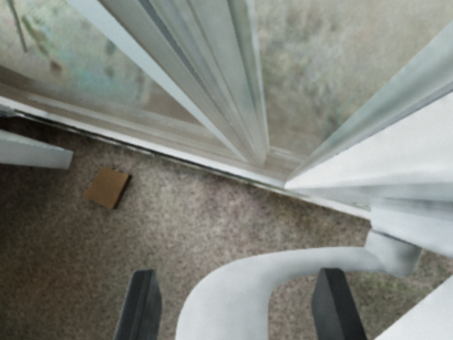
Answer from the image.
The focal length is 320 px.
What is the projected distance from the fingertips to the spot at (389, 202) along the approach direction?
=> 3.0 cm.
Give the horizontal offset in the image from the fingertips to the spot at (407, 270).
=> 7.4 cm to the right.
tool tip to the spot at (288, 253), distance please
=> 3.7 cm.
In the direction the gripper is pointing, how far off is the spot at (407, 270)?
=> 2.1 cm.
